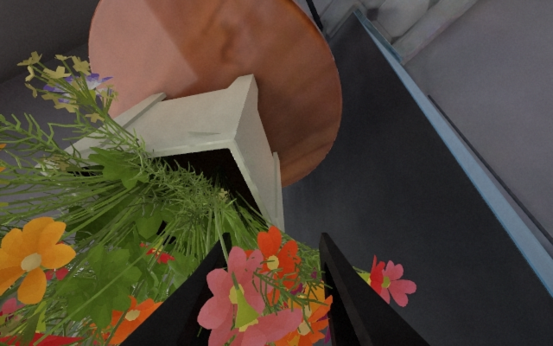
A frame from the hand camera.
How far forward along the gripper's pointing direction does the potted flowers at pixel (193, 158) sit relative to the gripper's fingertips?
3.5 inches

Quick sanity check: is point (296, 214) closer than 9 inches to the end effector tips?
no

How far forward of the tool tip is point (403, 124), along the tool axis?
9.0 inches

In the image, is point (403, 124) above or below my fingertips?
above

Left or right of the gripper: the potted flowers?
left

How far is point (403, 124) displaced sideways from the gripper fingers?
right 7.6 inches

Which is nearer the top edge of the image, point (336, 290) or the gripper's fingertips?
the gripper's fingertips

